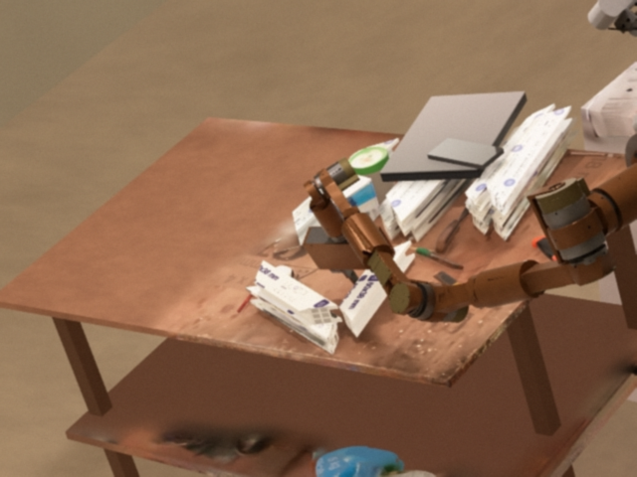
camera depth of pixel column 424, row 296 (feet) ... 13.4
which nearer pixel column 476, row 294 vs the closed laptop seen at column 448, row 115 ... pixel column 476, row 294
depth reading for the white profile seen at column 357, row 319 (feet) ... 14.5
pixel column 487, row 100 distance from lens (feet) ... 16.1
